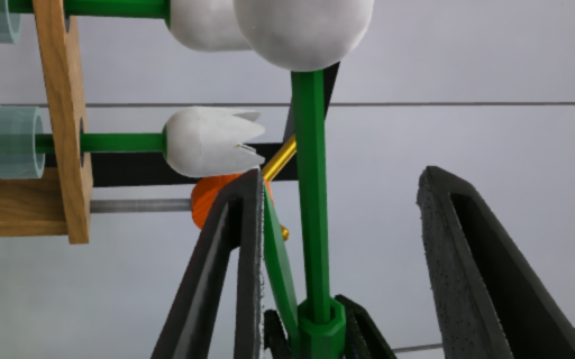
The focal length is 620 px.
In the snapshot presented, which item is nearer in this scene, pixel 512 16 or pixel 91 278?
pixel 512 16

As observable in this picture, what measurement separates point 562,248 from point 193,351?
30.29 inches

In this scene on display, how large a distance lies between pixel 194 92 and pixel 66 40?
32.1 centimetres

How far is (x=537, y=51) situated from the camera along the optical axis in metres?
0.563

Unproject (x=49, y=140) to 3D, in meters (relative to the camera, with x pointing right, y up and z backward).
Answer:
(-0.090, 0.015, -0.237)

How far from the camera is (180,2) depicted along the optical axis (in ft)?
0.643

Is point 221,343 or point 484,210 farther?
point 221,343

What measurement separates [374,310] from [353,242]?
0.447 feet

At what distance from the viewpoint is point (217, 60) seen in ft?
1.654

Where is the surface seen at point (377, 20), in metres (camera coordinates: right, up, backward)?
(0.074, 0.130, -0.511)

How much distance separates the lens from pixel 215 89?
1.709 feet

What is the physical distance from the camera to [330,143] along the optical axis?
0.583 m

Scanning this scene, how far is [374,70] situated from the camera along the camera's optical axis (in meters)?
0.541

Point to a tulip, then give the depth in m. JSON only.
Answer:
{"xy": [337, 29], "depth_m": 0.119}

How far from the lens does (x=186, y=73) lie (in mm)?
506

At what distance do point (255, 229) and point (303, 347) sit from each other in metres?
0.115

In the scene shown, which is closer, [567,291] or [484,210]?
[484,210]

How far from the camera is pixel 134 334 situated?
2.328 ft
